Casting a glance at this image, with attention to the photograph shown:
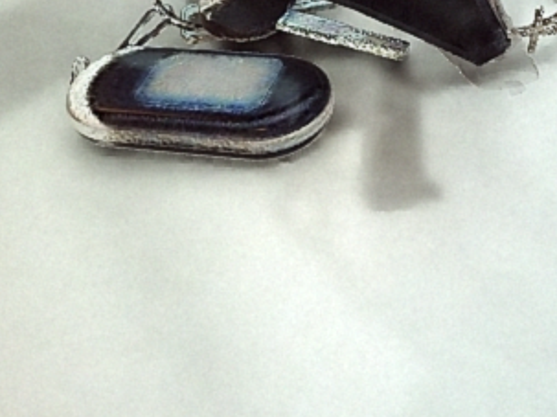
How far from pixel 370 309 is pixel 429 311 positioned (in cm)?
1.3

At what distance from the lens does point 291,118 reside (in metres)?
0.36

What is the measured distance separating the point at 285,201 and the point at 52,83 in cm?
9.4

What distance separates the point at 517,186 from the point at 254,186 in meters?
0.07

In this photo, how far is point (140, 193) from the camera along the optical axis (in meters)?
0.36

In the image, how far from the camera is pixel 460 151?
35.5 cm

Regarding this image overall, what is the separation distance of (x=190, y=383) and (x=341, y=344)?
0.03m

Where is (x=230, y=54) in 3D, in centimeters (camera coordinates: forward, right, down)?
(38.2, -1.3, -4.1)

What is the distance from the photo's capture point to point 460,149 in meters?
0.35

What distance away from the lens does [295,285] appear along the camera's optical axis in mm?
328

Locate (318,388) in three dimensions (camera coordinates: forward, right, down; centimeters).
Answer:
(30.2, 0.9, 3.8)

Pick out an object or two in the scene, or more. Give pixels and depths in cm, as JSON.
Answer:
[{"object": "thin metallic hoop", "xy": [534, 32], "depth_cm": 36.8}]

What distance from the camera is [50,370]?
0.32m

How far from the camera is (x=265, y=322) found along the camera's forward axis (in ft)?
1.05

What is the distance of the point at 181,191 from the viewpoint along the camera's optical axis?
36.1 centimetres

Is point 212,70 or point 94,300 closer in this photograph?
point 94,300
